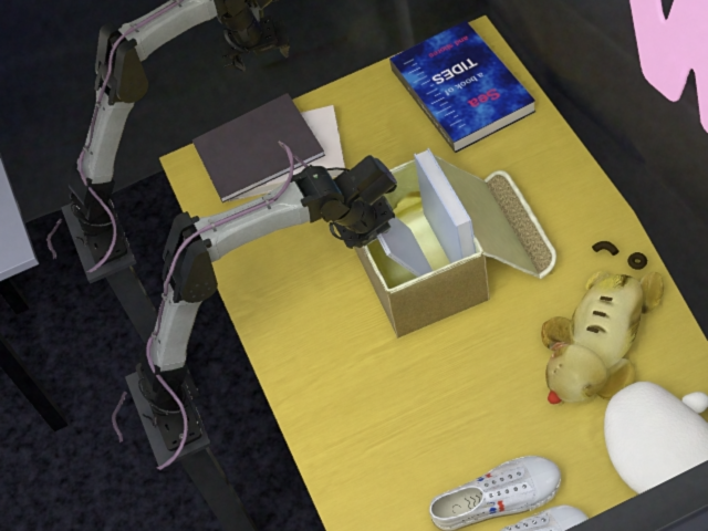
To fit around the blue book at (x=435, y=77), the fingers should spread twenty centimetres.
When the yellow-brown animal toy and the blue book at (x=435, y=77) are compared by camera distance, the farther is the blue book.
